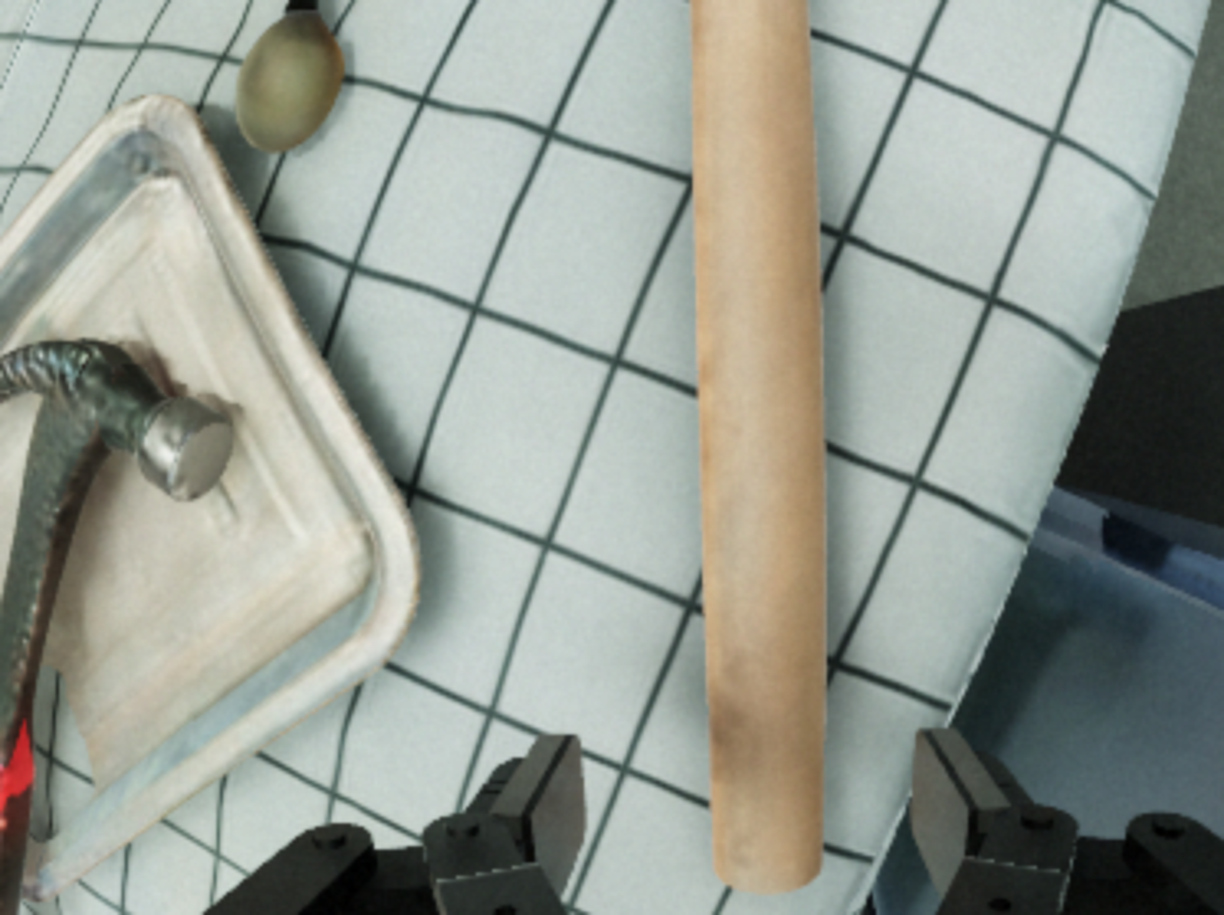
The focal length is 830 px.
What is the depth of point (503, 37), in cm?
17.3
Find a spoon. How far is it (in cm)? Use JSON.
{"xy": [306, 86], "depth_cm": 16.7}
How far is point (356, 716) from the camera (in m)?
0.208
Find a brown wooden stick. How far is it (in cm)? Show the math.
Pixel: (766, 372)
Edge pixels: (699, 420), (823, 417)
Size in pixels = sqrt((823 - 699)^2 + (420 - 417)^2) = 124 px
Actual size ≈ 2.6 cm
Distance = focal length * actual size / size in pixels = 830 * 2.6 / 124 = 17.4 cm
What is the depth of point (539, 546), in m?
0.198
